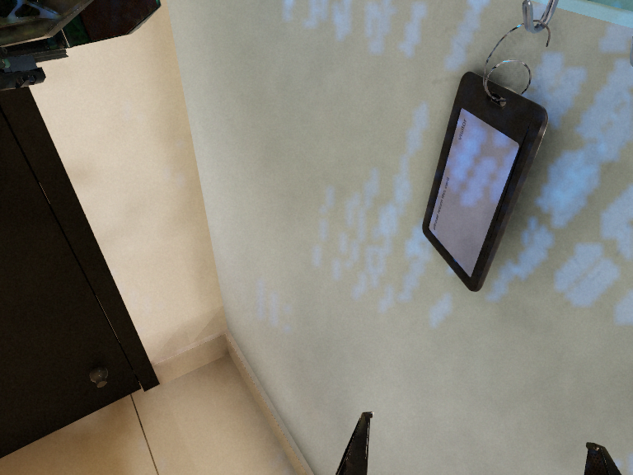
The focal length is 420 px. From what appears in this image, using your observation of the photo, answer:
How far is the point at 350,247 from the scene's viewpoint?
41.3 centimetres

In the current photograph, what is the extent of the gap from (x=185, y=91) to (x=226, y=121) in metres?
0.175

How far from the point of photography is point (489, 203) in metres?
0.222

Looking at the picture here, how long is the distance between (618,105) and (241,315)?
0.859 m

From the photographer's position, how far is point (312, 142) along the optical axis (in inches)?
15.89

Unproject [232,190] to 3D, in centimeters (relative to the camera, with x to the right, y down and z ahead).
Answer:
(-13.8, -7.7, 67.8)

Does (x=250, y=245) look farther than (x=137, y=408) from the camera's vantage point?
No

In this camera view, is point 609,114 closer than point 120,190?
Yes

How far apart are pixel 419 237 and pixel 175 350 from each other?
0.957m

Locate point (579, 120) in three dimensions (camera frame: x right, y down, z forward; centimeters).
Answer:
(12.1, -5.4, 19.1)

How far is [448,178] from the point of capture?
10.05 inches

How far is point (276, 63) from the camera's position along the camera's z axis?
409mm

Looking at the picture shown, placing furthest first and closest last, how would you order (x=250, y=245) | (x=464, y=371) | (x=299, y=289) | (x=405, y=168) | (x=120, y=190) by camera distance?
(x=120, y=190) > (x=250, y=245) > (x=299, y=289) > (x=464, y=371) > (x=405, y=168)

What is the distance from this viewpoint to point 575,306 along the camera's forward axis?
0.743 ft

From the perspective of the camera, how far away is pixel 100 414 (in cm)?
107.5

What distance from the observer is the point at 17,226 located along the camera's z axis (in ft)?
2.289

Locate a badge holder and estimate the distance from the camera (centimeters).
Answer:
(480,132), 22.3 centimeters

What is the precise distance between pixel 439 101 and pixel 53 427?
3.902 ft
